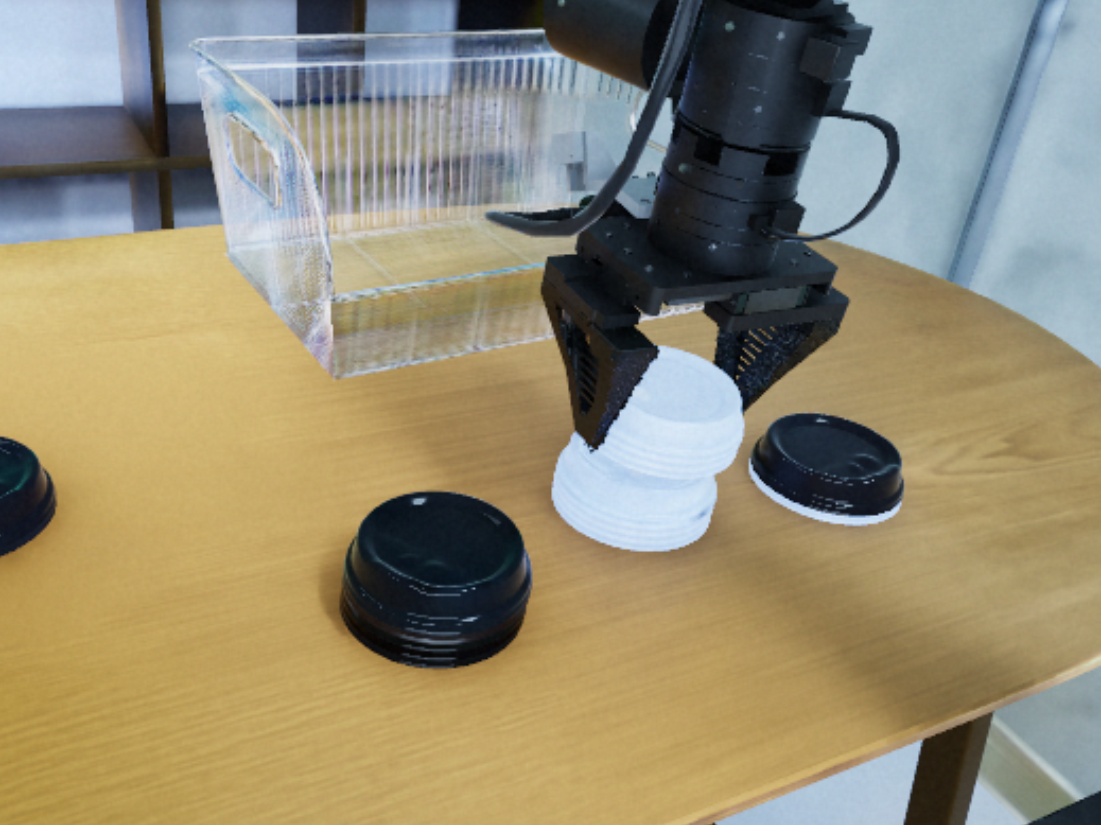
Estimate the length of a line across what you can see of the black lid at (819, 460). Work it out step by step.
Real size ≈ 7.9 cm
Opposite edges: (757, 440), (903, 488)
Size in pixels = √((903 − 757)² + (488 − 440)²) = 154 px
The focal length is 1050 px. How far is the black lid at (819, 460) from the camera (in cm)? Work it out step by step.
Depth = focal length × real size / size in pixels = 1050 × 7.9 / 154 = 53.9 cm
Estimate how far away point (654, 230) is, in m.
0.46
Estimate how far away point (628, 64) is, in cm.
44.1
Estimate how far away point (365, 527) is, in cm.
44.9
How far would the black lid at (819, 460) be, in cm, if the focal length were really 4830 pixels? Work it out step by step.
Depth = focal length × real size / size in pixels = 4830 × 7.9 / 154 = 247.8 cm
